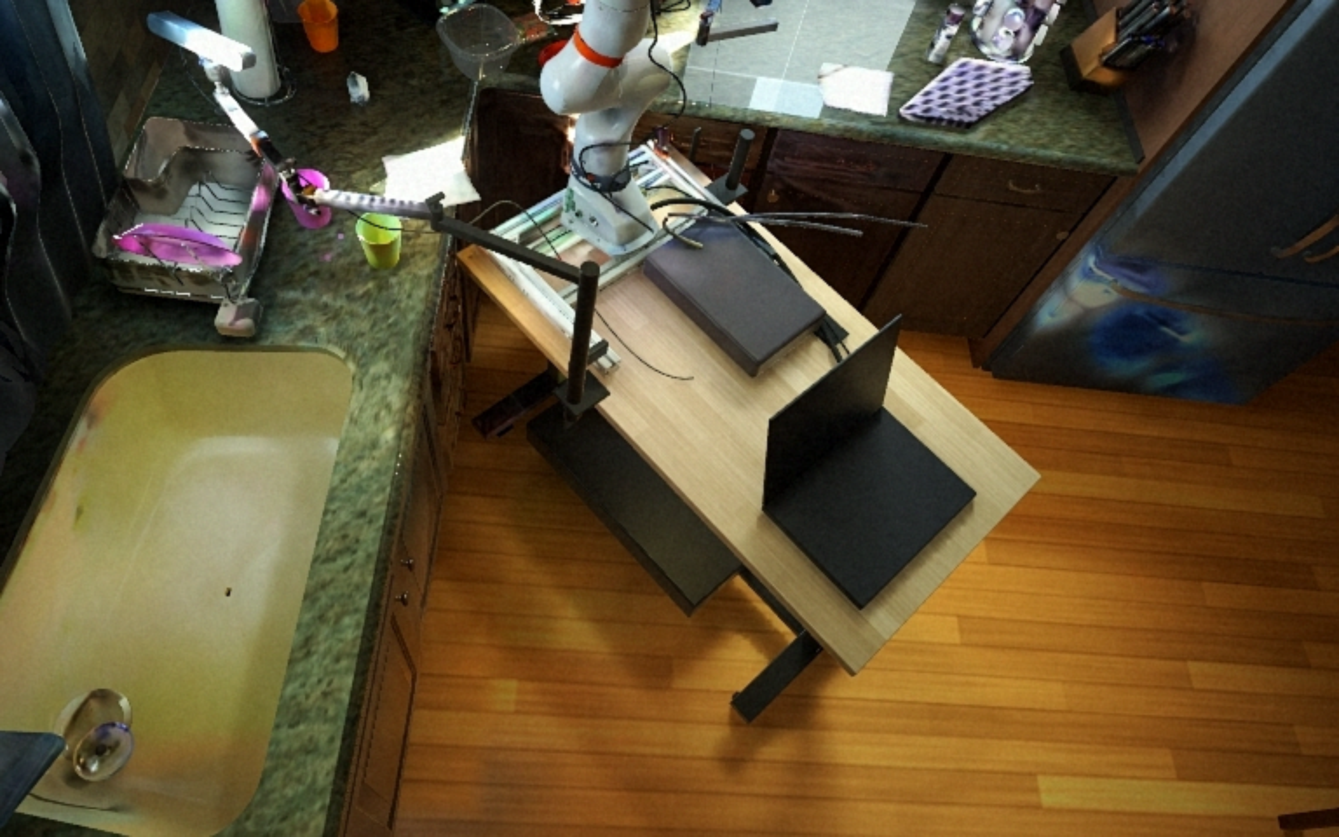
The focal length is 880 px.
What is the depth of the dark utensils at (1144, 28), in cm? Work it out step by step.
True span: about 13.5 cm
Edge pixels: (1121, 8), (1164, 46)
Span in the image = sqrt((1164 - 1121)^2 + (46 - 8)^2) = 57 px
Depth = focal length * true span / span in the image = 880 * 13.5 / 57 = 208.4 cm
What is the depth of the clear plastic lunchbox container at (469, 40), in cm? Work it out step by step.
True span: about 15.9 cm
Edge pixels: (450, 55), (511, 20)
Span in the image = sqrt((511 - 450)^2 + (55 - 20)^2) = 70 px
Depth = focal length * true span / span in the image = 880 * 15.9 / 70 = 199.9 cm
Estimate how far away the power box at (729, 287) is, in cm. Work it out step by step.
True span: about 33.6 cm
Edge pixels: (680, 240), (792, 348)
Span in the image = sqrt((792 - 680)^2 + (348 - 240)^2) = 156 px
Depth = focal length * true span / span in the image = 880 * 33.6 / 156 = 189.5 cm
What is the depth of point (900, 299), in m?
2.69
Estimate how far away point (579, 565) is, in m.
2.40
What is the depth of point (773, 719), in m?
2.29
